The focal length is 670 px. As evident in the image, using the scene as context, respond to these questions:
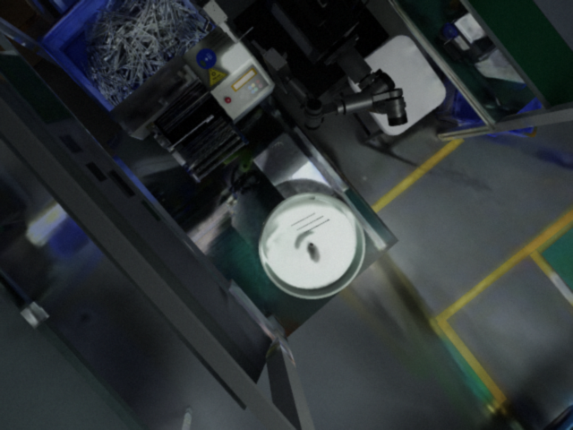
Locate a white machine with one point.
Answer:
(183, 104)

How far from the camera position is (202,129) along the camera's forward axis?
2353mm

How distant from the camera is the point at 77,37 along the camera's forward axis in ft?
8.967

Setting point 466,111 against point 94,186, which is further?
point 466,111

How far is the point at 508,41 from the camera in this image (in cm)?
214.0

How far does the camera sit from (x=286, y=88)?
6.950 feet

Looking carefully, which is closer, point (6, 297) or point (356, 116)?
point (6, 297)

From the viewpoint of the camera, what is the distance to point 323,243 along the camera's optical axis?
2564 mm

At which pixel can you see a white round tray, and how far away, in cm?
(291, 253), 255.7 cm

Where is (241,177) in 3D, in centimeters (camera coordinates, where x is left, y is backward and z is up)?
(17.3, -255.9, 14.2)

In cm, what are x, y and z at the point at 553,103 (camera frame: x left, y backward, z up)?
(-87.1, -217.4, 36.3)

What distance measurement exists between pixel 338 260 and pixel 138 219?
868mm

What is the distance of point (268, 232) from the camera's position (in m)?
2.545

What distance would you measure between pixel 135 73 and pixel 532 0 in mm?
1546

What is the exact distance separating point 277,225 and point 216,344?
126.8 cm

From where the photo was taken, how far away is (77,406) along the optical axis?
8.397 ft

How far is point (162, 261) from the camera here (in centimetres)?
197.7

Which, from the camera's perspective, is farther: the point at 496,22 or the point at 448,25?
the point at 448,25

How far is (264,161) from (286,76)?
0.520m
